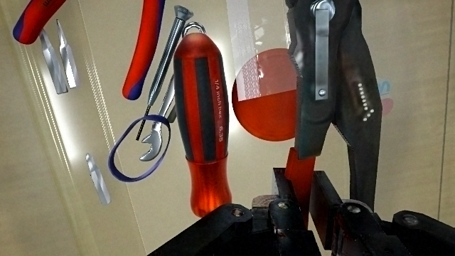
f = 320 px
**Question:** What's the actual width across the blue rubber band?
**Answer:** 31 mm.

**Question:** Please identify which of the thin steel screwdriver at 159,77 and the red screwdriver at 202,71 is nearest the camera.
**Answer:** The red screwdriver.

